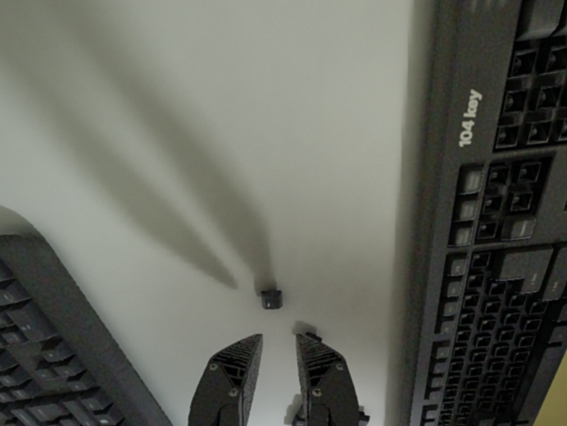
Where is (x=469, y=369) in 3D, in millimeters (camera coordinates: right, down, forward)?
(172, 145, 207)

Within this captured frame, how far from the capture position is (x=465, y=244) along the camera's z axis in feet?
0.51

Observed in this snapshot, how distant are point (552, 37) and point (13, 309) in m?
0.39

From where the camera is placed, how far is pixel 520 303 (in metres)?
0.18

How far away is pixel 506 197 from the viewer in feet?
0.51

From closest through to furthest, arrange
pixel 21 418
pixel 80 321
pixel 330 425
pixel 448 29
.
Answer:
pixel 330 425, pixel 448 29, pixel 80 321, pixel 21 418

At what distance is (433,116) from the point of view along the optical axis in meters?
0.14

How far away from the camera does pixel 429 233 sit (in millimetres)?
159

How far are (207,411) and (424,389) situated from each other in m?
0.21

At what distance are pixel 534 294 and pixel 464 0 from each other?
20.9cm

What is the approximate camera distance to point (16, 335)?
0.605 feet

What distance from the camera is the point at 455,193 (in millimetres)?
148

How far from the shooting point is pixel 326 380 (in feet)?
0.40

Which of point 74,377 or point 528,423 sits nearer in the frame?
point 74,377

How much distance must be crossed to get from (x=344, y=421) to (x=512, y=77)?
0.20 m

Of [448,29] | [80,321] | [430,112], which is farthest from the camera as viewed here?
[80,321]

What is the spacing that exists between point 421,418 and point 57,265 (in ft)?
1.19

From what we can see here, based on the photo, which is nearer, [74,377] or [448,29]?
[448,29]

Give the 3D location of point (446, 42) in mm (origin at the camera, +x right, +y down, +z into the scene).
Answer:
(88, -91, 126)

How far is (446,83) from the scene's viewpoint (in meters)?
0.13

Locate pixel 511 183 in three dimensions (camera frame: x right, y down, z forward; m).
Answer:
(0.152, -0.019, 0.153)

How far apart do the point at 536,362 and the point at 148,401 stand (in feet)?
1.22
